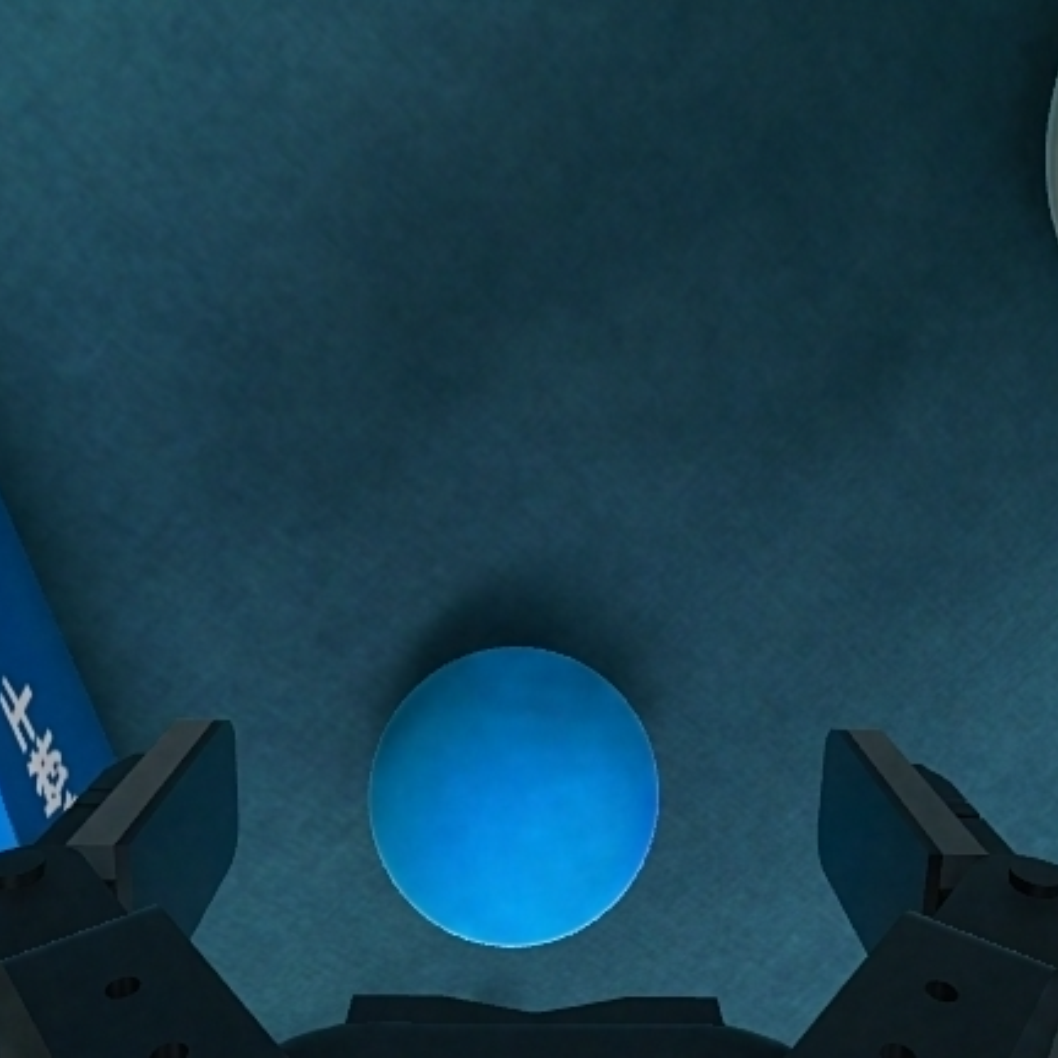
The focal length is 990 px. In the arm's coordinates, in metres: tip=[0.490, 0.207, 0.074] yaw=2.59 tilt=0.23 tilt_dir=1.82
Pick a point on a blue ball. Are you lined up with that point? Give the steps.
Blue ball: at (493, 738)
Spot straight below the gripper: (472, 549)
Gap right in the picture ≈ -0.002 m
Gap up in the picture ≈ -0.020 m
Picture right, in the arm's axes = (cos(yaw), sin(yaw)) = (cos(2.59), sin(2.59)) = (-0.852, 0.524)
Picture up, in the arm's axes = (-sin(yaw), cos(yaw)) = (-0.524, -0.852)
Move = gap right × picture right + gap up × picture up = -0.002 × (-0.852, 0.524) + (-0.020) × (-0.524, -0.852) = (0.012, 0.016) m
Goal = tip + move = (0.490, 0.207) + (0.012, 0.016) = (0.502, 0.223) m
Distance to move = √(0.012² + 0.016²) = 0.02000 m
Lined up (within 0.02 m)? 0.02000 ≥ 0.02, so no
